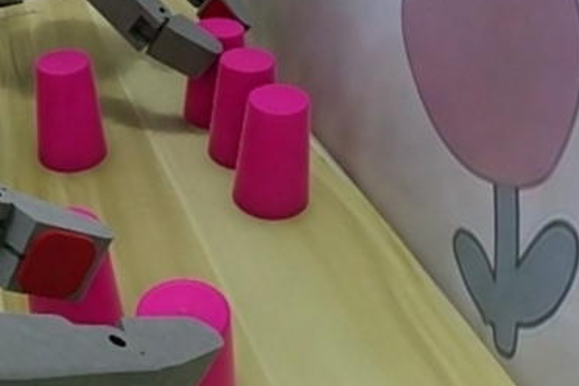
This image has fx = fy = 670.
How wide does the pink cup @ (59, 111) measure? 5.0 centimetres
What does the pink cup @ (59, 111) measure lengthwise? 9.8 centimetres
